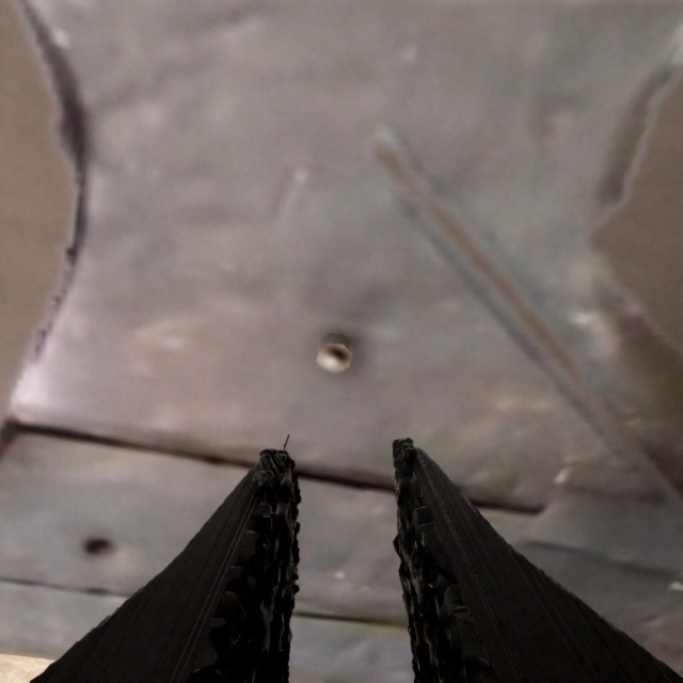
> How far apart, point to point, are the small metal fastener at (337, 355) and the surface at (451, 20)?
6.8cm
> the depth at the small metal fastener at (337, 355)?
13.2cm
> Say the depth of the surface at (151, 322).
13.3cm
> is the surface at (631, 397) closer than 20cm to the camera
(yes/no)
Yes
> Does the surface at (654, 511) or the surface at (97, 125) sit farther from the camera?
The surface at (654, 511)
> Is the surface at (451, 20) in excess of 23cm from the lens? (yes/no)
No
